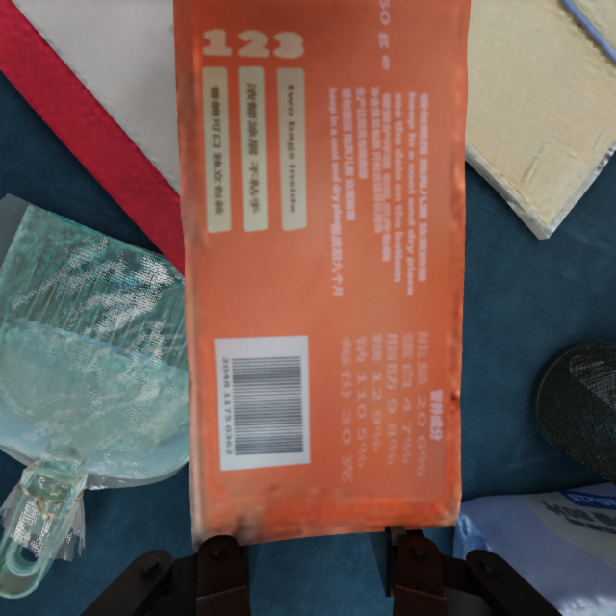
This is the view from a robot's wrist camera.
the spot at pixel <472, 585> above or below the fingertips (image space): below
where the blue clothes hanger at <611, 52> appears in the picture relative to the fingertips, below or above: above
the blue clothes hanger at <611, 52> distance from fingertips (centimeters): 31
